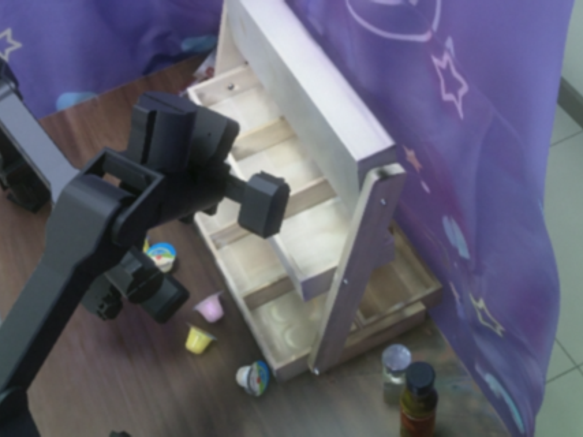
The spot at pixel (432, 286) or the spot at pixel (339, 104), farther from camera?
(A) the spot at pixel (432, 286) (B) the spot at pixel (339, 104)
A
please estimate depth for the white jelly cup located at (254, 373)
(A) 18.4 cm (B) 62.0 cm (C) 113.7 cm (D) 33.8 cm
C
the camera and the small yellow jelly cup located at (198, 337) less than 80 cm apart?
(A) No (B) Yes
A
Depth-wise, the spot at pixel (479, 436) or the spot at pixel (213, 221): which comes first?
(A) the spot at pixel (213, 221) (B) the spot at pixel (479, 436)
B
